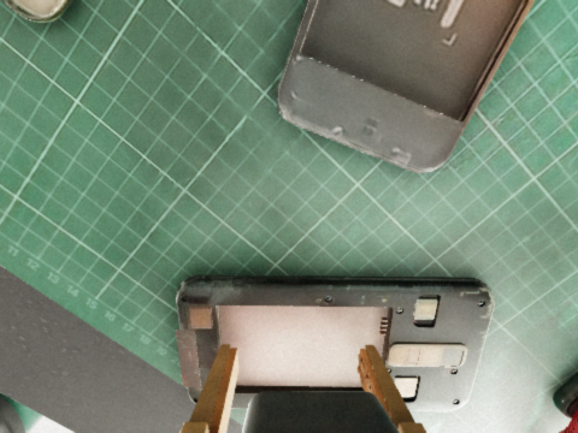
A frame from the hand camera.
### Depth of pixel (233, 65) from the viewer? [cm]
About 9.7 cm.

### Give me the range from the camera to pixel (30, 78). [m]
0.098 m, roughly.

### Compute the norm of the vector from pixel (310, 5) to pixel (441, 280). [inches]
Straight line: 4.6 in.

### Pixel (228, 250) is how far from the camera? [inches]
About 4.6 in from the camera.

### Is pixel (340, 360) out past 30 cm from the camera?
no

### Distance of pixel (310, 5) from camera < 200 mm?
yes

